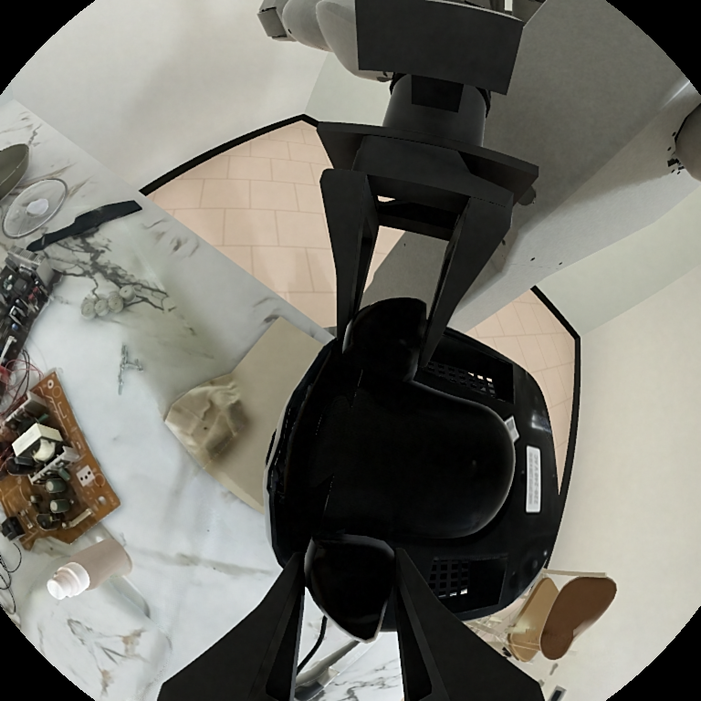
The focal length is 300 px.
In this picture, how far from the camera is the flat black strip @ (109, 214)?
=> 304 mm
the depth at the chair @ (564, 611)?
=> 651 mm
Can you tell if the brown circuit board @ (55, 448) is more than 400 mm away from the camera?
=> nope
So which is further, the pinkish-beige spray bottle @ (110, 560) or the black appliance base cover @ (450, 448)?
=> the pinkish-beige spray bottle
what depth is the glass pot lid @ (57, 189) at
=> 269 mm
